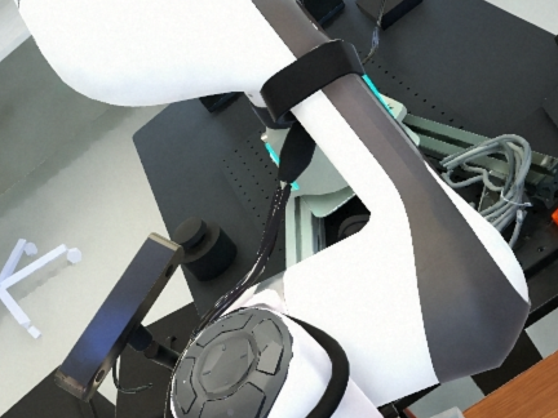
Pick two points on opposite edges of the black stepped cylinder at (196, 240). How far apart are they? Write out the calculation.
True size ~ 9.5 cm
Opposite edges: (180, 224), (225, 270)
Apparent size = sqrt((225 - 180)**2 + (270 - 224)**2) = 64 px
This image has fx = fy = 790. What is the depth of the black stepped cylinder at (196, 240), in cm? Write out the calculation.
Distance = focal length * true size / apparent size = 790 * 9.5 / 64 = 117.3 cm
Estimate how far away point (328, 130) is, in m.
0.418
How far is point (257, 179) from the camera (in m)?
1.240
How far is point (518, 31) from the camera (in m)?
1.088
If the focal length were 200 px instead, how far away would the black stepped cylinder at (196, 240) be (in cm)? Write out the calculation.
Distance = focal length * true size / apparent size = 200 * 9.5 / 64 = 29.7 cm
